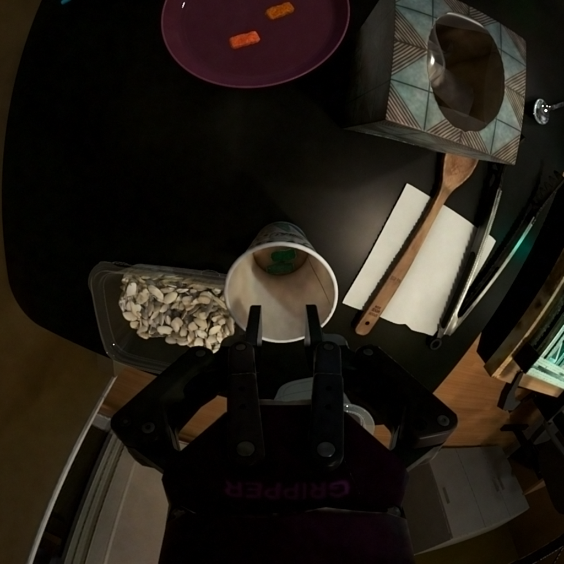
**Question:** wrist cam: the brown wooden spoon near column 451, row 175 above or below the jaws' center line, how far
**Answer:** up 86mm

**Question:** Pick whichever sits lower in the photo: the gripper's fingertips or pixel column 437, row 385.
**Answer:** pixel column 437, row 385

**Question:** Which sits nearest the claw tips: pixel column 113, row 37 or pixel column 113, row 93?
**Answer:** pixel column 113, row 93

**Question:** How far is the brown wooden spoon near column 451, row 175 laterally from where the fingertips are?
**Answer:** right 190mm

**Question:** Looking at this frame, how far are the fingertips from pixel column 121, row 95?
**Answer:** 299mm

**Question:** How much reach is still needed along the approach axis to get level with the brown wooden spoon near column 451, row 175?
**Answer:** 144mm

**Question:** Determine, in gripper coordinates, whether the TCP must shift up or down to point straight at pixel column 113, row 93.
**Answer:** up

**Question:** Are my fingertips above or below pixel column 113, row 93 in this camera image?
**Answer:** below

